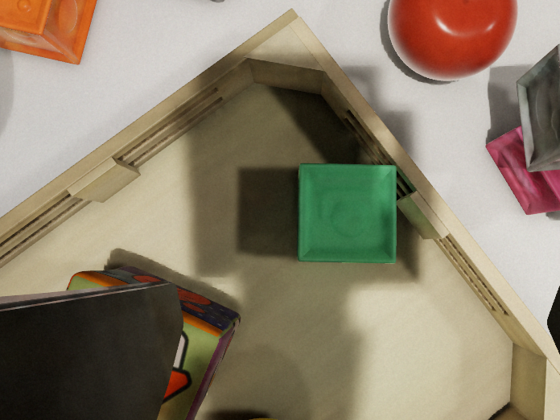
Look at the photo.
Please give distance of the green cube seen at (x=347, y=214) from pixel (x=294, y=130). ~8 cm
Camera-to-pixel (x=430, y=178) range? ~35 cm
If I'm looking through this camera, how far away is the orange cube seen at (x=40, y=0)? ~32 cm
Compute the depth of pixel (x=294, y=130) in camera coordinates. ~35 cm
